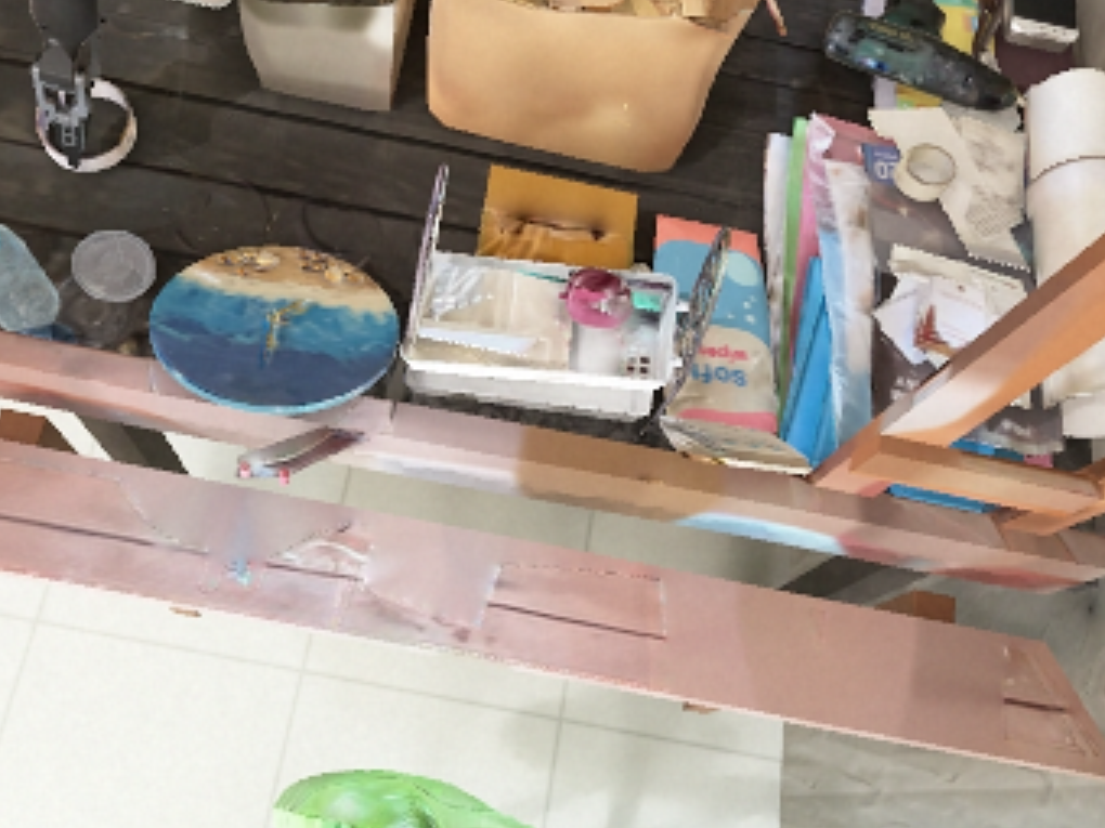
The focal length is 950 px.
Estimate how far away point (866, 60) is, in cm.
95.0
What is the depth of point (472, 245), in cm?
89.1
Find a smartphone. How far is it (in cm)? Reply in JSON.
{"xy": [1054, 21], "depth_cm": 99.9}
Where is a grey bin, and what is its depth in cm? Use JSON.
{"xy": [365, 11], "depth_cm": 80.3}
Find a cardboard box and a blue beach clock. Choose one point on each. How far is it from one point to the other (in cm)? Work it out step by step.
Cardboard box: pixel (515, 92), depth ~ 85.4 cm
Blue beach clock: pixel (274, 358), depth ~ 76.3 cm
Gap in the image plane ~ 32.1 cm
Depth gap = 85.4 - 76.3 = 9.1 cm
Straight-line distance = sqrt(gap in the image plane**2 + depth gap**2) = sqrt(32.1**2 + 9.1**2) = 33.4 cm
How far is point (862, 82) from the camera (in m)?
0.994
